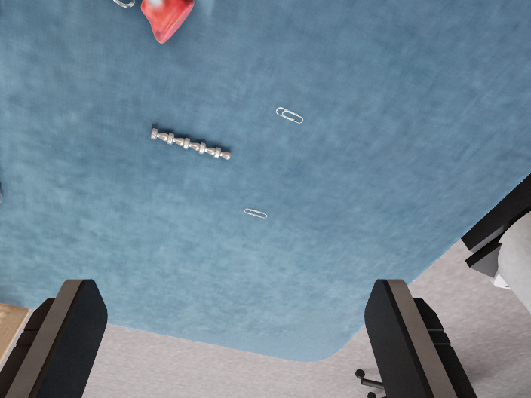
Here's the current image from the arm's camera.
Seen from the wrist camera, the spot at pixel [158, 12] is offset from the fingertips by 5.8 centimeters to the left.
